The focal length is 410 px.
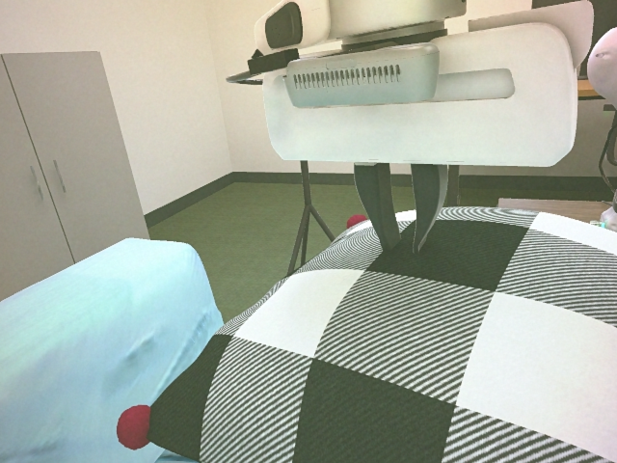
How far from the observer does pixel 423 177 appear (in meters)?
0.275

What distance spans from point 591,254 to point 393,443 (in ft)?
0.630

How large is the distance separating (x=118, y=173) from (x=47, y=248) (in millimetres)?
492

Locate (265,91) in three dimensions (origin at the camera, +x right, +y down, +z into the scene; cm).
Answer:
(-3.1, -10.3, 30.0)

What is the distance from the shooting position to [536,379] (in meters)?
0.201

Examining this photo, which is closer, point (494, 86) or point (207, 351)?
point (494, 86)

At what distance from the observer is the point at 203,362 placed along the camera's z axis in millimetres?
314

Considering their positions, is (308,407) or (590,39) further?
(308,407)

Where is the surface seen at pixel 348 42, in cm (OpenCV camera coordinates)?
(2.4, -11.3, 24.7)

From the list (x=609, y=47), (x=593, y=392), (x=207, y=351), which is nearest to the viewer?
(x=593, y=392)

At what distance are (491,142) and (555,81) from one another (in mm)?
42

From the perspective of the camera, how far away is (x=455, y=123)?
0.791 ft

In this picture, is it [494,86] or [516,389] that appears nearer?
[516,389]

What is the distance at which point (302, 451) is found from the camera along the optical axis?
0.244 m

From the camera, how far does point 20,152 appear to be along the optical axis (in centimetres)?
159.2

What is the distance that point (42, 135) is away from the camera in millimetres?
1666

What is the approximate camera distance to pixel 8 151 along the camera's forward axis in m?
1.551

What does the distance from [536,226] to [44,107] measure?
6.247ft

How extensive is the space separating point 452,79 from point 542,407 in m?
0.176

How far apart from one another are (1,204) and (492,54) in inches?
71.81

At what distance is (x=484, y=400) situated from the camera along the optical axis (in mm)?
203

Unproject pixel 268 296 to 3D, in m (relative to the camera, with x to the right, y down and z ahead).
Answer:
(-0.034, 0.055, 0.349)

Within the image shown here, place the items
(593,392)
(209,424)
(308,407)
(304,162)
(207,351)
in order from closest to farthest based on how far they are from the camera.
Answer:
(593,392) < (308,407) < (209,424) < (207,351) < (304,162)
